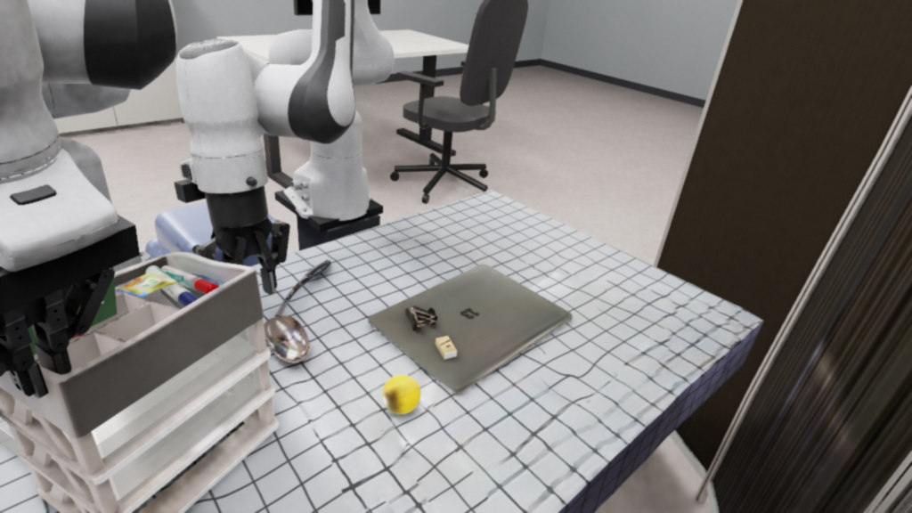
Q: Set the gripper width for the yellow ball: how wide is it, in mm? Leave out the unit.
A: 51
Q: Roughly how far is the gray laptop at pixel (x=476, y=311) from the yellow packet at pixel (x=135, y=286) in the actual scene, in mm? Leave out the unit.
A: 536
